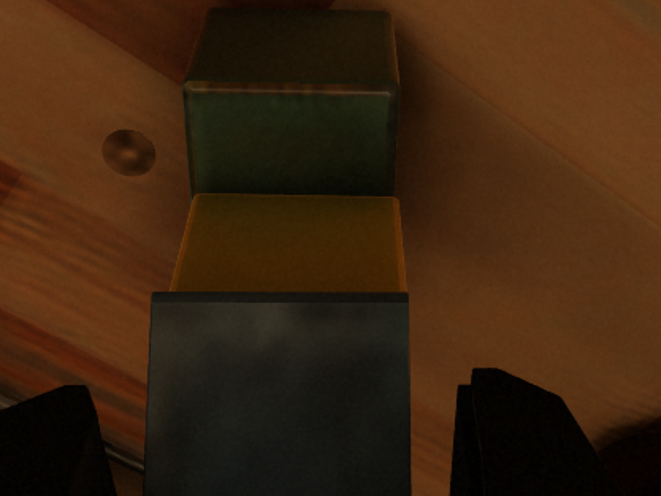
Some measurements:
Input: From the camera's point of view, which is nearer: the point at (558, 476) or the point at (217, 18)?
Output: point at (558, 476)
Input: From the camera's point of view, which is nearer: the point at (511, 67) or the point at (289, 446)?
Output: point at (289, 446)
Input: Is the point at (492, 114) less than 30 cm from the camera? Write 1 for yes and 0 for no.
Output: 1
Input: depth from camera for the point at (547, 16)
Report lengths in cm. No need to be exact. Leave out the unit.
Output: 15
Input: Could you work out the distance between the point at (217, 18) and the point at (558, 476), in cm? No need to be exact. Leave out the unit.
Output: 9
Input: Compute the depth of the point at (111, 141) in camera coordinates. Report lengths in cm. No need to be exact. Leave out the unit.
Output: 16
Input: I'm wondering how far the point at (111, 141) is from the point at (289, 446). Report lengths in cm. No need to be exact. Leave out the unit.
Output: 8
